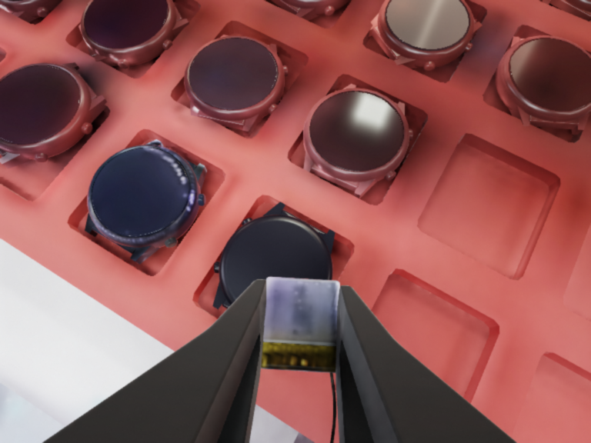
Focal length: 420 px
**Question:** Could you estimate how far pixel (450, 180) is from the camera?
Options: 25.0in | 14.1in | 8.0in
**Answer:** 8.0in

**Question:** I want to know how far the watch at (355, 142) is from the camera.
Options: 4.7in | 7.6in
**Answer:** 7.6in

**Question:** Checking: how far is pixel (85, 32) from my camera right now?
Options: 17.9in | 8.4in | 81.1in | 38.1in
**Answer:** 8.4in

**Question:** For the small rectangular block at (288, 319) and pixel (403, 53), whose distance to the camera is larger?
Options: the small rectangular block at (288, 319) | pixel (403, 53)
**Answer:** pixel (403, 53)

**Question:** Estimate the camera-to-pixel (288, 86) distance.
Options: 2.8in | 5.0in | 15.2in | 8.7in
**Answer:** 8.7in

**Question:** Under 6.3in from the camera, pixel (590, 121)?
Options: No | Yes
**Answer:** No

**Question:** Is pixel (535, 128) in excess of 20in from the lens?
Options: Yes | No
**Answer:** No

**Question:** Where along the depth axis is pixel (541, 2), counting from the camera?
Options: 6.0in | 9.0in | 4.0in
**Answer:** 9.0in

